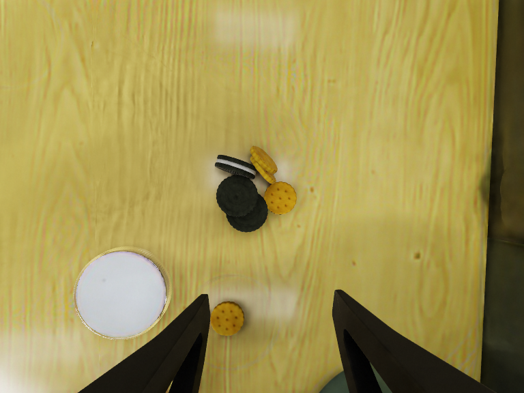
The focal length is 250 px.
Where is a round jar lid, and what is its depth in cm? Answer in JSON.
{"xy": [129, 306], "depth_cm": 24.0}
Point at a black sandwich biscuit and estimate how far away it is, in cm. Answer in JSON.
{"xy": [230, 198], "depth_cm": 23.8}
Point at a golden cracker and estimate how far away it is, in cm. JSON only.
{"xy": [230, 316], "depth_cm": 25.5}
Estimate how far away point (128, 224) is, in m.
0.252
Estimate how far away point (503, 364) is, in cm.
26.1
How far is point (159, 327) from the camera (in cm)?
25.5
